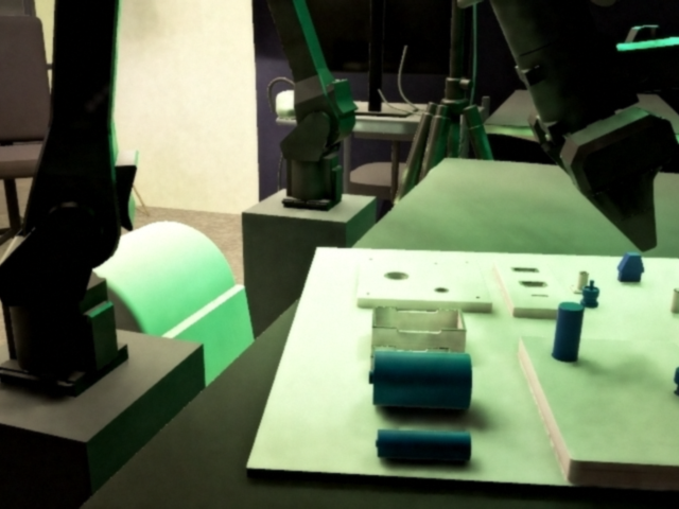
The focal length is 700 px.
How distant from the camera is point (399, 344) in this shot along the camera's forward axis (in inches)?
19.54

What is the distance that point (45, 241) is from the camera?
41.7cm

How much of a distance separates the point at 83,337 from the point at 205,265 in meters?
0.312

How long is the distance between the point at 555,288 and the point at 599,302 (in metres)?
0.038

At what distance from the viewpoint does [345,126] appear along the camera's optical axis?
88.1 centimetres

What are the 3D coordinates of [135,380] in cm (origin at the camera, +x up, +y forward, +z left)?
(-8.5, 47.5, 13.8)

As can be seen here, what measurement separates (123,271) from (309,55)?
36.4 cm

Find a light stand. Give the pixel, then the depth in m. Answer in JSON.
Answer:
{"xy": [432, 124], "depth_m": 1.245}

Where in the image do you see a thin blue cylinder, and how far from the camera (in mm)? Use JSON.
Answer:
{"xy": [439, 445], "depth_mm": 372}

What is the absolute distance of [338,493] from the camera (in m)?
0.361

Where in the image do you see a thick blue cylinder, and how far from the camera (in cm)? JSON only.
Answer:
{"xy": [403, 384], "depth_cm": 41.4}

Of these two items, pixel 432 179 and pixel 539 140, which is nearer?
pixel 539 140

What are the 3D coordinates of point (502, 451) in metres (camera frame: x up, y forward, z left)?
(-0.108, 0.388, -0.089)

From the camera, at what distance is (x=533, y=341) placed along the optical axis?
0.489 m

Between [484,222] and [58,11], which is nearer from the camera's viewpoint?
[58,11]

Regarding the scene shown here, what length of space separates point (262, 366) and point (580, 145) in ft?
0.836

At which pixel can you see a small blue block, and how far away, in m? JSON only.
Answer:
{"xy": [633, 261], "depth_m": 0.637}

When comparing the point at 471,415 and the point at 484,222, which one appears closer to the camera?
the point at 471,415

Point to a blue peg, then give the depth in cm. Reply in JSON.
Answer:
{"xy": [572, 317], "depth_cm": 45.1}

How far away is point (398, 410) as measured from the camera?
0.426 metres

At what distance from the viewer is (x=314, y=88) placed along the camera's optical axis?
0.863 meters

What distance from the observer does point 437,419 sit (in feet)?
1.370
